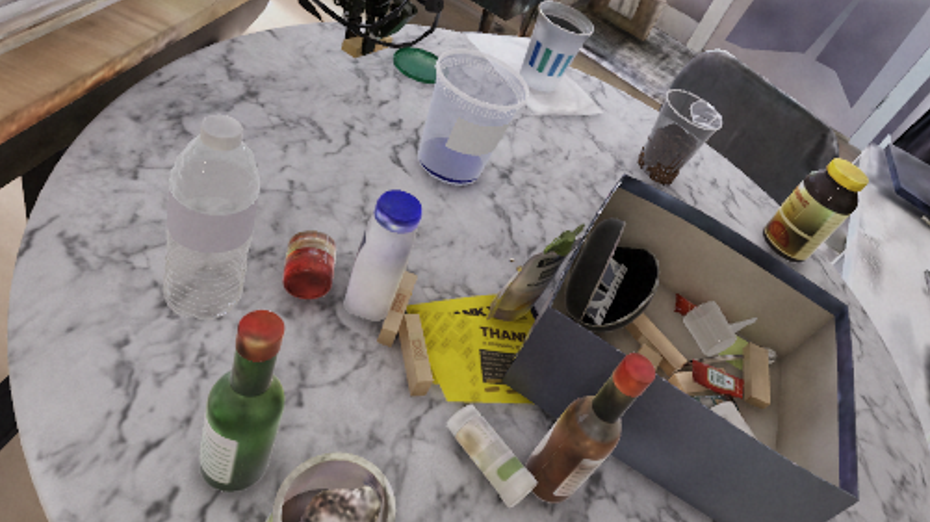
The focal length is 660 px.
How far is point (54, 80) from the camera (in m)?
0.64
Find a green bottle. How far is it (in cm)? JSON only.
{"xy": [231, 469], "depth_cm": 45.7}
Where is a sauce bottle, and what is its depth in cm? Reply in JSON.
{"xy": [591, 446], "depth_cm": 51.3}
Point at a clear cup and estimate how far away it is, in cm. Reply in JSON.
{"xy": [695, 129], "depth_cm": 95.7}
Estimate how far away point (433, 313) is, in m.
0.67
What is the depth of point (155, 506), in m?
0.46
